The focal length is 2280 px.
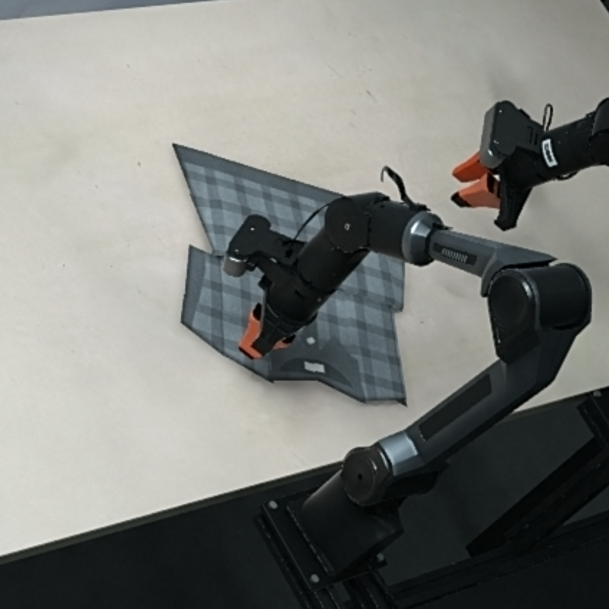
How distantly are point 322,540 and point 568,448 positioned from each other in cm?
166.0

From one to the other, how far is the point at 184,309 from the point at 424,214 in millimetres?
380

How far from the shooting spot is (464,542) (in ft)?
12.373

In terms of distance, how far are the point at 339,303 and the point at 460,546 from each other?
3.622ft

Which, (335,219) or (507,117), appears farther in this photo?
(507,117)

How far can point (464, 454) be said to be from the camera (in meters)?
3.897

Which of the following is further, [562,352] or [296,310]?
[296,310]

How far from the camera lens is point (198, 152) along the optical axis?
2774 mm

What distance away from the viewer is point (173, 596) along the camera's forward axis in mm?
3362

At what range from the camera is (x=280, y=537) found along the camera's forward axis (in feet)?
8.073

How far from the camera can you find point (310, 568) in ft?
8.063

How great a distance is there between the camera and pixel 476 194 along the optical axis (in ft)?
8.929

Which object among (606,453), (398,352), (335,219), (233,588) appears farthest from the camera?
(233,588)

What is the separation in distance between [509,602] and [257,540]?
930 millimetres

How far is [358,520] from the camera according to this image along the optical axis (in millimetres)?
2424

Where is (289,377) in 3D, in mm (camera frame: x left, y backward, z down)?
(17, -2633, 84)

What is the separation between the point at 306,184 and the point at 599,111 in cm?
41.0

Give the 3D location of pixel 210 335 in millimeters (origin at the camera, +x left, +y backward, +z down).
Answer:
(107, -2602, 35)

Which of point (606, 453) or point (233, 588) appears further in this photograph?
point (233, 588)

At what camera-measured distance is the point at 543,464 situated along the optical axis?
13.109 feet

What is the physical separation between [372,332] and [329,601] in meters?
0.411

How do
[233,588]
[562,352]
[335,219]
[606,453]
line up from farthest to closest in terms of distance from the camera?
[233,588] → [606,453] → [335,219] → [562,352]

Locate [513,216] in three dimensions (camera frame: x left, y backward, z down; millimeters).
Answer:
(-247, -2690, -104)
